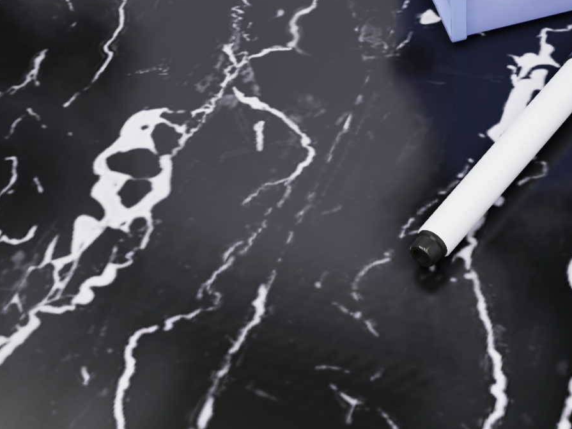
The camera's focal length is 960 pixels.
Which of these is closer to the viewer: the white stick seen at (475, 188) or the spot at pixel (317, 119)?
The white stick seen at (475, 188).
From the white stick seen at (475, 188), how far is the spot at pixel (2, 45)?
~168 mm.
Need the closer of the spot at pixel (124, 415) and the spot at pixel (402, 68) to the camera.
The spot at pixel (124, 415).
